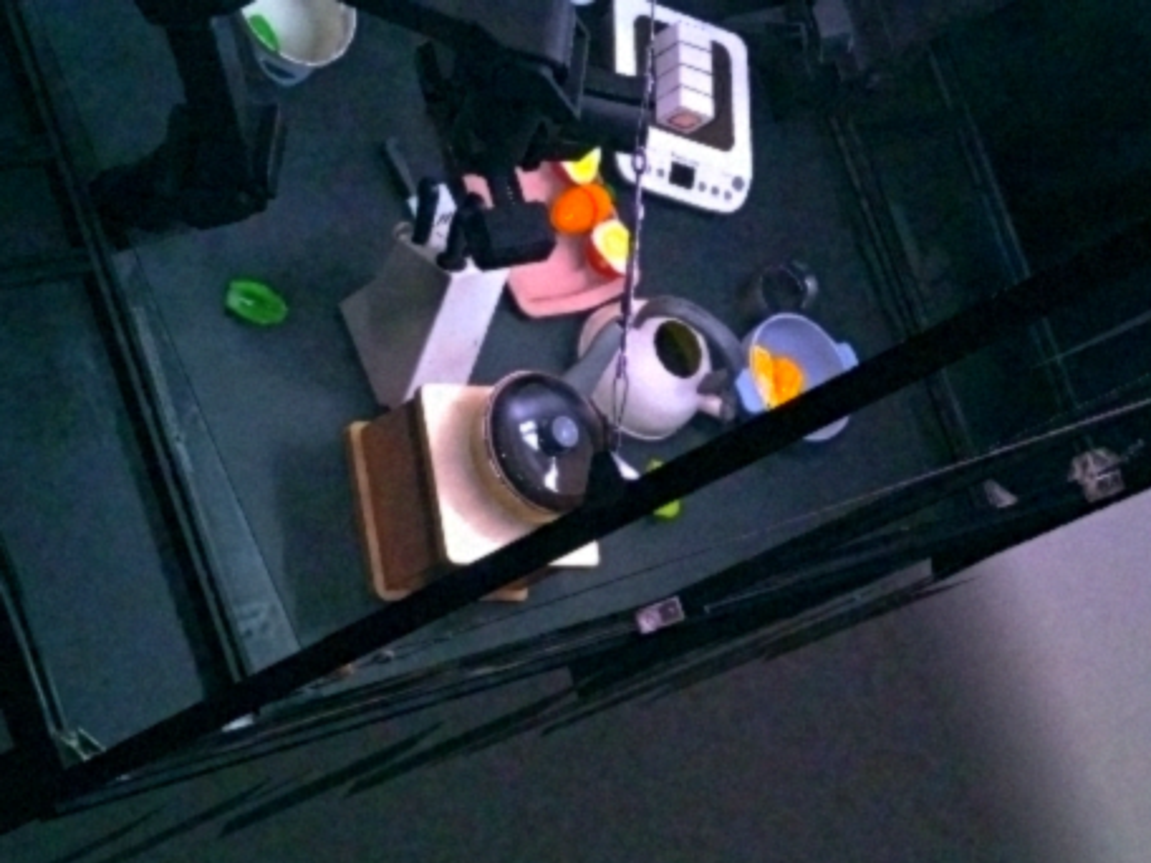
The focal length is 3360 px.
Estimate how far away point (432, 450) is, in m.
2.621
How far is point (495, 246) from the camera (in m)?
2.485
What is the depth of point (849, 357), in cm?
303.9
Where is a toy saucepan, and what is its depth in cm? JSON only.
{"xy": [488, 478], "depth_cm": 261.6}
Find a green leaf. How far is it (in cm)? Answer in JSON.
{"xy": [238, 293], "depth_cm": 267.4}
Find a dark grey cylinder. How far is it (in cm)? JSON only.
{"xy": [750, 296], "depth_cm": 303.1}
